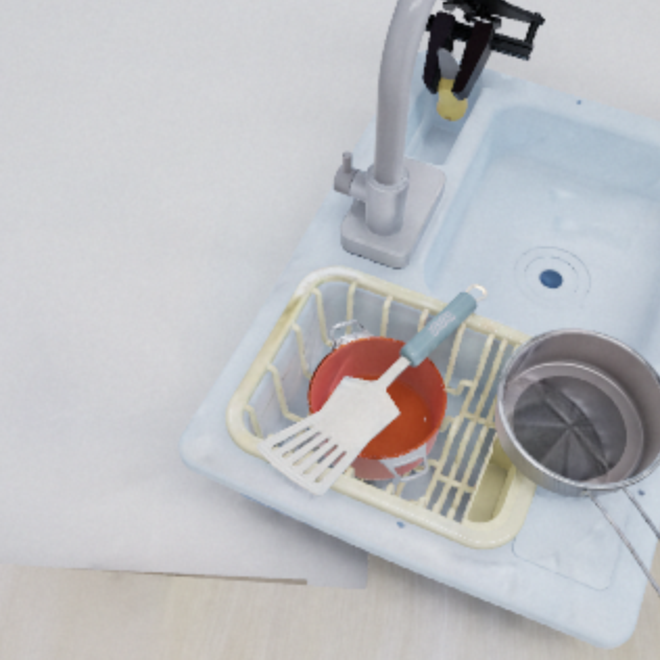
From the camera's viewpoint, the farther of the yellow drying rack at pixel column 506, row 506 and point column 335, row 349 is point column 335, row 349.
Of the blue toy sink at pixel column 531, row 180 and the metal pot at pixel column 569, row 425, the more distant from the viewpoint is the blue toy sink.
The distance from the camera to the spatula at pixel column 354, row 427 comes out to seventeen inches.
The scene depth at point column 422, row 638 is eighteen inches.
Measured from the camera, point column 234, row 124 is twenty-nine inches away.
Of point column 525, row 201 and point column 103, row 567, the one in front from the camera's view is point column 103, row 567.
